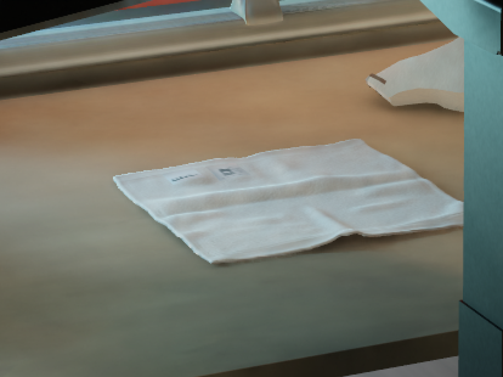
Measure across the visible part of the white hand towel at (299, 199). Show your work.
Real size ~ 30.5 cm
Edge pixels: (155, 221), (428, 180)
Size in the image = sqrt((428 - 155)**2 + (221 - 180)**2) = 276 px
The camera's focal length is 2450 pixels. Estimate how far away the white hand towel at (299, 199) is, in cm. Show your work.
Depth = focal length * real size / size in the image = 2450 * 30.5 / 276 = 270.7 cm
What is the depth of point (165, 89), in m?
3.008
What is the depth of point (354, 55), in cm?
313.1
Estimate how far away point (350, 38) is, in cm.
315.1
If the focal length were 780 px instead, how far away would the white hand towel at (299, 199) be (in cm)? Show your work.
Depth = focal length * real size / size in the image = 780 * 30.5 / 276 = 86.2 cm
